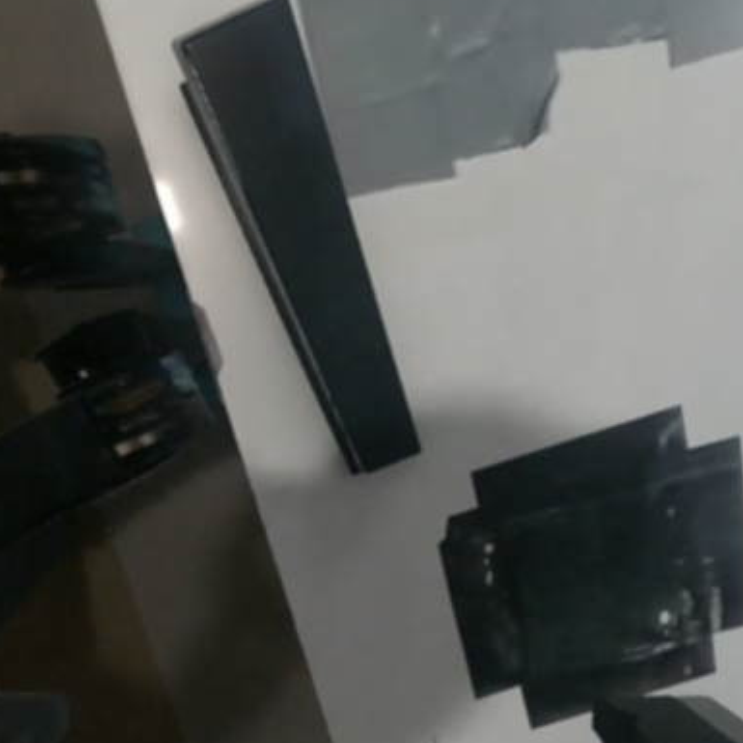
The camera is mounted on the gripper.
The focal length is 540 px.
How far sideways, vertically and forward or back is the black stapler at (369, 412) from the tool tip? Report lengths in cm. Roughly is fine. -> right 2, up 5 and forward 12
How far left/right must the TCP travel to sit in line with the point at (512, 525)? Report lengths in cm. Roughly is fine. -> right 9
What distance separates the point at (512, 525) from the camera? Report lengths in cm. Roughly is fine. Number only. -> 26
